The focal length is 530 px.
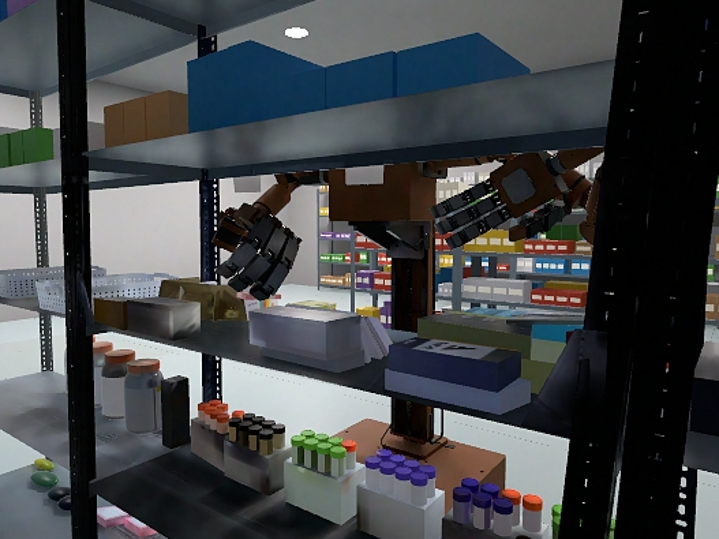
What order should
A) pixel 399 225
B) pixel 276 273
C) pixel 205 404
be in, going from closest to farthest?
pixel 276 273, pixel 205 404, pixel 399 225

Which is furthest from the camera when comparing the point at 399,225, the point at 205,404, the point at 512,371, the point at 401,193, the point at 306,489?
the point at 399,225

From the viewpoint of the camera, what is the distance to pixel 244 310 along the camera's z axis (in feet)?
3.961

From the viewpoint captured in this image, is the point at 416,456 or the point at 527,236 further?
the point at 416,456

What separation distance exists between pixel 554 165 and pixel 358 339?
1.848 ft

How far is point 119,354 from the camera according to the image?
1.643 meters

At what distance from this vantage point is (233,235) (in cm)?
134.2

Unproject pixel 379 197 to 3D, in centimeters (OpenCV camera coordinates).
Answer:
(5.9, -21.3, 154.7)

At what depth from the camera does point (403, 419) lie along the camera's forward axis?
189.0 cm

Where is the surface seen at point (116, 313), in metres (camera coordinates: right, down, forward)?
(-0.528, 0.095, 1.123)

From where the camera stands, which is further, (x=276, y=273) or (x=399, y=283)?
(x=399, y=283)

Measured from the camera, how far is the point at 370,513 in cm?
104.6

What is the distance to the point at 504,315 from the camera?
0.895 metres

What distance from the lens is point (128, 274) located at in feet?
5.372

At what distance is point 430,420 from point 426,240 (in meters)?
0.603

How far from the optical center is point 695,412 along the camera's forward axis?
0.585 m

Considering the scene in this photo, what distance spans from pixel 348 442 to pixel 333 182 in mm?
824

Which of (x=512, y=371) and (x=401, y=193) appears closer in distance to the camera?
(x=512, y=371)

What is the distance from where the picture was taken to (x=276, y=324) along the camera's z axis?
0.832 m

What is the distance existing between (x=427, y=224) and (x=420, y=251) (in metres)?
0.091

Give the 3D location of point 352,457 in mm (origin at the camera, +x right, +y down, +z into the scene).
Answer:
(-15, 400, 1121)

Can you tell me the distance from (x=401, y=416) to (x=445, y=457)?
20.2 centimetres

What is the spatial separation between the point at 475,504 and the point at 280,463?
0.485 m
